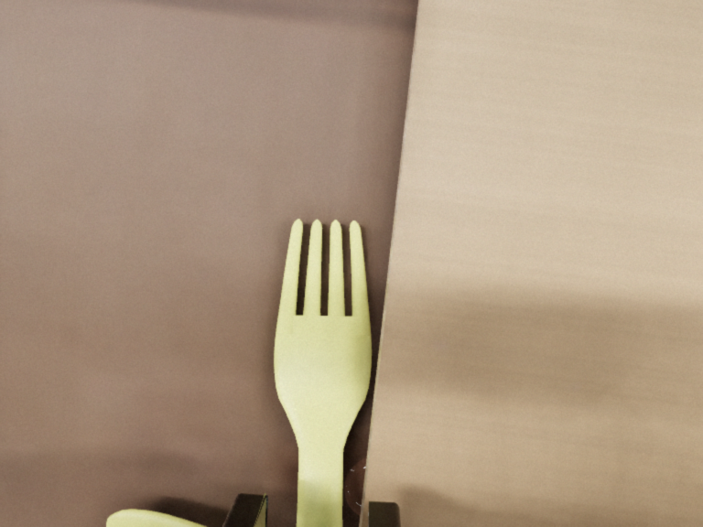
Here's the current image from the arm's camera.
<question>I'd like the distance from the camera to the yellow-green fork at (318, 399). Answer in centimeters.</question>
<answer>Close to 17.8 cm.</answer>
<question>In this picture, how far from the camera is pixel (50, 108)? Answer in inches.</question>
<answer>Pixel (50, 108) sits about 7.1 in away.</answer>
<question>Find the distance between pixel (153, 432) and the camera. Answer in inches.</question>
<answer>Its depth is about 7.4 in.</answer>
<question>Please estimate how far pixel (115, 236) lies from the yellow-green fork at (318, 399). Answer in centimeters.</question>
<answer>Roughly 7.5 cm in a straight line.</answer>
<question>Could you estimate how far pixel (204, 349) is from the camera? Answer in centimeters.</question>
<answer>Estimated at 18.5 cm.</answer>
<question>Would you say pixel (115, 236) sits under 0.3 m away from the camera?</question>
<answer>Yes</answer>
